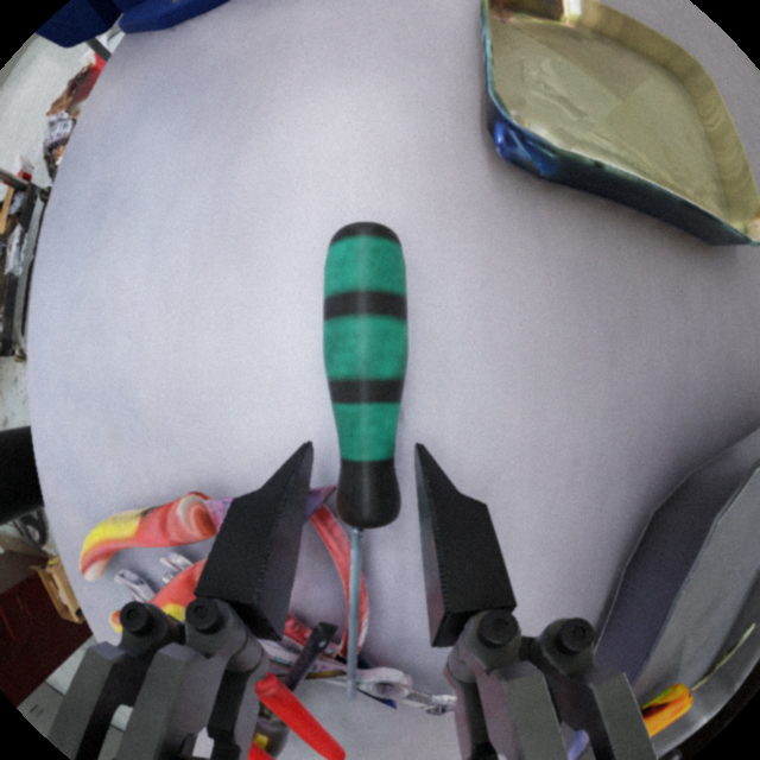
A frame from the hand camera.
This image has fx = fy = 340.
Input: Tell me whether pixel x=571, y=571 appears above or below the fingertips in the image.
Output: Below
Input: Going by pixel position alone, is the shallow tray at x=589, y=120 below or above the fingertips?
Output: Above
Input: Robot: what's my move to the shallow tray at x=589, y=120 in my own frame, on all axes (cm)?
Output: Right 11.4 cm, up 13.6 cm, forward 7.7 cm
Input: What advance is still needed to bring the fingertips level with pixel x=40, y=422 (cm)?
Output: Approximately 1.6 cm
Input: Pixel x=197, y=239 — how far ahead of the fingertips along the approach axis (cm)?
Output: Approximately 5.1 cm
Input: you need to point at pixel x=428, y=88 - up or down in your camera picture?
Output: Up
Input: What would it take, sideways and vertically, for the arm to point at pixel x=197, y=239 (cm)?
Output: Left 7.2 cm, up 6.6 cm
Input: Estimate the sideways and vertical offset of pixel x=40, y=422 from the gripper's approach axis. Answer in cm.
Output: Left 19.2 cm, down 1.1 cm
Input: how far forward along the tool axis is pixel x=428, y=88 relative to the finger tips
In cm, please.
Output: Approximately 8.3 cm
